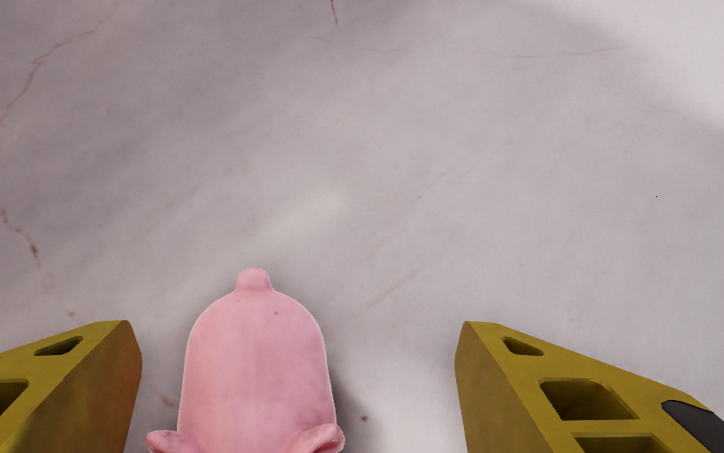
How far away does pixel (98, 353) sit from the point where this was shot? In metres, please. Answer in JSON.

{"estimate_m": 0.085}

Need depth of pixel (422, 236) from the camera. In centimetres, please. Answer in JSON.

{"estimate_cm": 14.5}

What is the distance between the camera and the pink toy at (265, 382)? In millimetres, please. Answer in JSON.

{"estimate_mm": 95}

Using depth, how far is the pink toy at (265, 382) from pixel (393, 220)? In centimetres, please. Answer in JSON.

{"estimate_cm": 6.6}

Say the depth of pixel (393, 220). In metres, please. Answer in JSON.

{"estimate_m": 0.148}

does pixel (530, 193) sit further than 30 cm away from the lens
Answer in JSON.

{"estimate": false}

